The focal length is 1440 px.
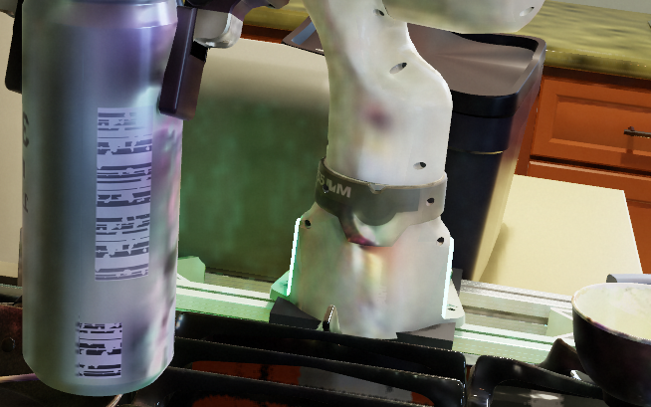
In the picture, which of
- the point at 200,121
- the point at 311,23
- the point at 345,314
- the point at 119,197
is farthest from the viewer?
the point at 311,23

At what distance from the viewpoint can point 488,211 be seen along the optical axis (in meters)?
1.499

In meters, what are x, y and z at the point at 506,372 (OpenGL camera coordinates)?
(0.125, -0.118, -0.995)

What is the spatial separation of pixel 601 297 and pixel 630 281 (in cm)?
60.6

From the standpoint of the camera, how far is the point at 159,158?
510 mm

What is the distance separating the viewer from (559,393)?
3.430 feet

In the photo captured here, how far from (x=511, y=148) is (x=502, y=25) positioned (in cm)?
37.5

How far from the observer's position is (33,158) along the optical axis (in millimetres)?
509

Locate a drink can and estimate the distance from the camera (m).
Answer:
(111, 332), 0.522 m

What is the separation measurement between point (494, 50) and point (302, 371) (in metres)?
0.754

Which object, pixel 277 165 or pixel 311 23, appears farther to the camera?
pixel 311 23

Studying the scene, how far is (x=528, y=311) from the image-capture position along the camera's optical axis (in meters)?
1.467

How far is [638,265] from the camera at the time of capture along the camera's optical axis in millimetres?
1738

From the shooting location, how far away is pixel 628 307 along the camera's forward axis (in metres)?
0.978

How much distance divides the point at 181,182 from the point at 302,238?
18.6 centimetres

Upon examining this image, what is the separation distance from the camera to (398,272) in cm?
129.4

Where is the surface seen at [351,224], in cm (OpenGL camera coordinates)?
(2.4, -1.9, -128.1)

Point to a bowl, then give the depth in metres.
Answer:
(633,348), 0.880 metres

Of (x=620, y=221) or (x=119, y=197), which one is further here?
(x=620, y=221)
